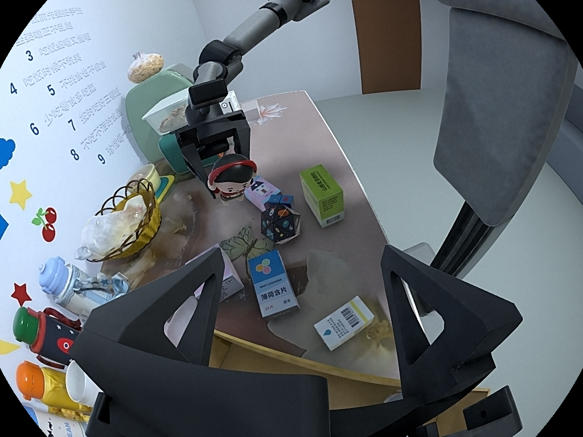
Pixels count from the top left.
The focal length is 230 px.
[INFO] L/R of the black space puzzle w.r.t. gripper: Left
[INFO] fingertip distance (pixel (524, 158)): 27.1 cm
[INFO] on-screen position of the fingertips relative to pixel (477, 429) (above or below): Above
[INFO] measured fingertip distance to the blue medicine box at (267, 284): 21.3 cm
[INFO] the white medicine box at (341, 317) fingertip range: 17.4 cm
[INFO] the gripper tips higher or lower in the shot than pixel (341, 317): Higher
